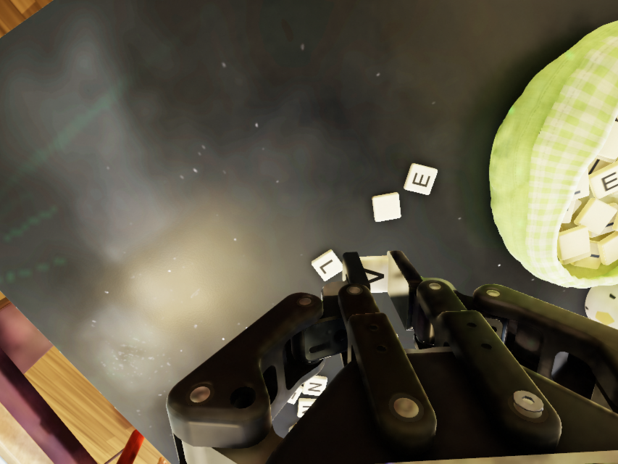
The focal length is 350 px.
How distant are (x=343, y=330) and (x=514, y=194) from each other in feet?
0.536

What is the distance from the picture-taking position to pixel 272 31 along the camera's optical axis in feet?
0.694

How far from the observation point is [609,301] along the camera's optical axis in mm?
256

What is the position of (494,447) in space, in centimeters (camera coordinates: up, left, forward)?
(-4.2, -3.6, 6.7)

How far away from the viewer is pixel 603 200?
0.724ft

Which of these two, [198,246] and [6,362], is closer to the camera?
[198,246]

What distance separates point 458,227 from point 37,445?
0.451 metres

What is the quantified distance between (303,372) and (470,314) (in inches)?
2.27

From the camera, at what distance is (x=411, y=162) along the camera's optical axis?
240mm

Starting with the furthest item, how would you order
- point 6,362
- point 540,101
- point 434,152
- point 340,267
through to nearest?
point 6,362 → point 340,267 → point 434,152 → point 540,101

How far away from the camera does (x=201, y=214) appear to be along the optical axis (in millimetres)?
250

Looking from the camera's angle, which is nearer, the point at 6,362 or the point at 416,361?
the point at 416,361

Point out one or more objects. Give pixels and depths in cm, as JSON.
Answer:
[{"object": "tile", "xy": [613, 175], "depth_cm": 20.4}]

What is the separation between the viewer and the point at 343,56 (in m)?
0.217

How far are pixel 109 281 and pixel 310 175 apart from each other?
173 millimetres

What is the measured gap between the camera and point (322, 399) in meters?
0.081

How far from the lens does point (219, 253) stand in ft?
0.853

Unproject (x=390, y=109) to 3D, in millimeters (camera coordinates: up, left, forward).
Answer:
(81, -54, 228)
